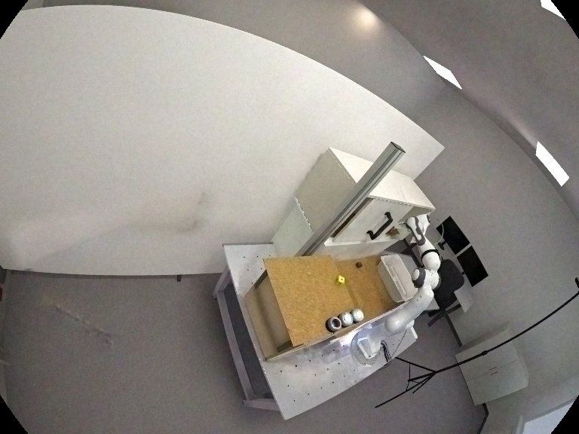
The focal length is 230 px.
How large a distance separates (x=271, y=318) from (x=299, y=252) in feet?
1.308

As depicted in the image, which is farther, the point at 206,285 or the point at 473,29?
the point at 206,285

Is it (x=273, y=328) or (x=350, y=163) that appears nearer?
(x=273, y=328)

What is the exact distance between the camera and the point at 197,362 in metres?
1.553

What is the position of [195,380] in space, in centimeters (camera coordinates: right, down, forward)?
(-74.5, 130.1, 143.6)

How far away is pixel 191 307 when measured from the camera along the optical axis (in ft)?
6.050

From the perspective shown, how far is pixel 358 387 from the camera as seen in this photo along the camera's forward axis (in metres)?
1.966

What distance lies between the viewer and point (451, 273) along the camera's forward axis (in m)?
2.444

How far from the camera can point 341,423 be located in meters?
1.610

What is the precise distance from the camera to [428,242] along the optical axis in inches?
50.23

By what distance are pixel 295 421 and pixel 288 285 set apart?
157.9 cm

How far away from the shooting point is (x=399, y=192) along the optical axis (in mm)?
1341

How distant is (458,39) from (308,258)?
2408mm

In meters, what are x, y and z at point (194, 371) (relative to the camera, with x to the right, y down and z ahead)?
(-0.764, 1.241, 1.482)

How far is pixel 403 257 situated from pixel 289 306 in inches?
80.26

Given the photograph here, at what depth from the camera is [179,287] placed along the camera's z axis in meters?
1.913

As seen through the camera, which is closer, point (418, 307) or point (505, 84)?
point (418, 307)
